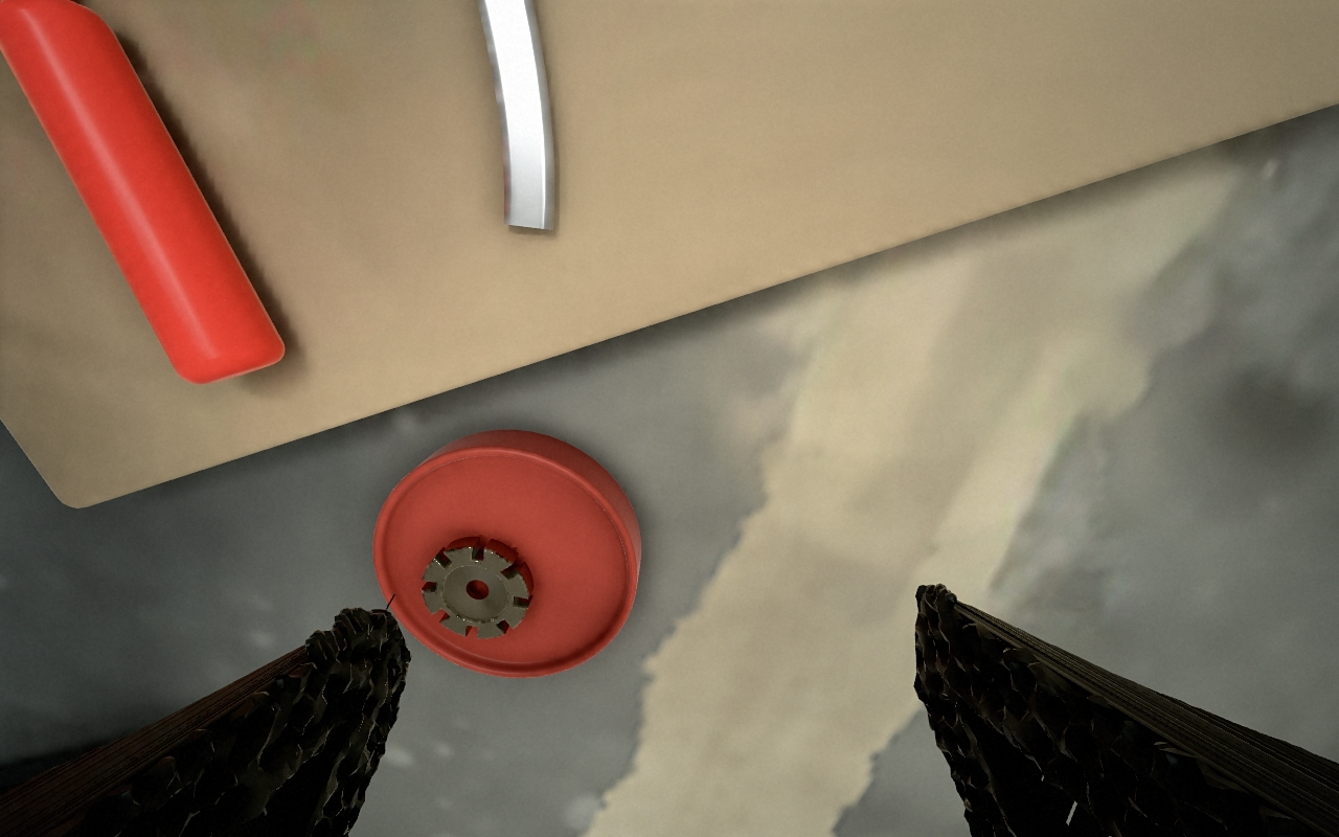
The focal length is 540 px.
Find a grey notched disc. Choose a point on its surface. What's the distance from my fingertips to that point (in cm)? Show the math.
Where the fingertips would meet: pixel (657, 628), depth ~ 9.6 cm
Grey notched disc: pixel (469, 556), depth ~ 17.8 cm
Forward = object depth - fingertip depth = 17.8 - 9.6 = 8.2 cm
Right of the fingertips ~ -6.4 cm
Down from the fingertips ~ 0.8 cm
Straight-line distance = sqrt(forward**2 + right**2 + down**2) = sqrt(8.2**2 + (-6.4)**2 + 0.8**2) = 10.4 cm
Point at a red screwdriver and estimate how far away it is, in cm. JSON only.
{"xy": [157, 203], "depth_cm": 12.9}
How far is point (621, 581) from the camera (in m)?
0.19
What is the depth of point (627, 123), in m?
0.14
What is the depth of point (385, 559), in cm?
18.7
